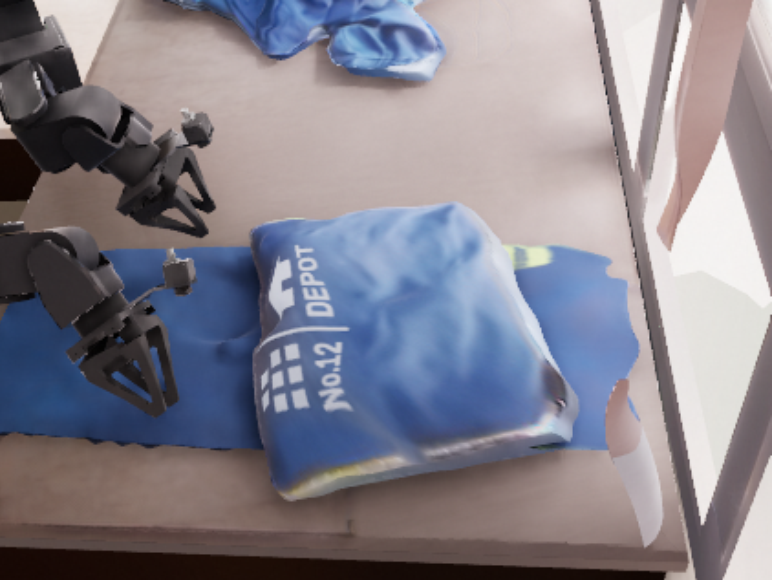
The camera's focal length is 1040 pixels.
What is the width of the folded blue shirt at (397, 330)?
about 29.4 cm
